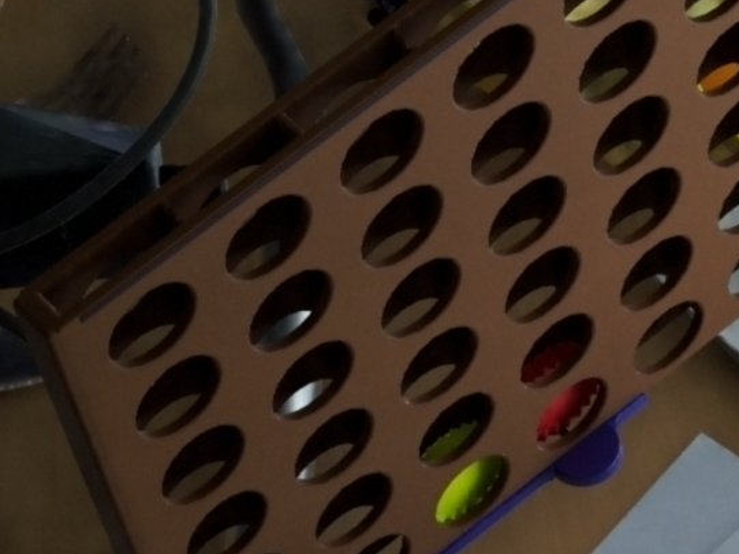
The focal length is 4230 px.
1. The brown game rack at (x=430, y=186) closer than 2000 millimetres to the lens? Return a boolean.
true
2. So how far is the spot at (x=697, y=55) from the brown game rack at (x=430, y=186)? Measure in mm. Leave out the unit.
78
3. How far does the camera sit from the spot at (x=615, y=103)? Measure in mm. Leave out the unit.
1056
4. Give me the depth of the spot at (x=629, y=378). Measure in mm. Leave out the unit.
1149
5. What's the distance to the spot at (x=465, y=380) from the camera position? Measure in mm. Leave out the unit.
1092
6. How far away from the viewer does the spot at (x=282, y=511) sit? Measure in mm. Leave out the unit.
1074
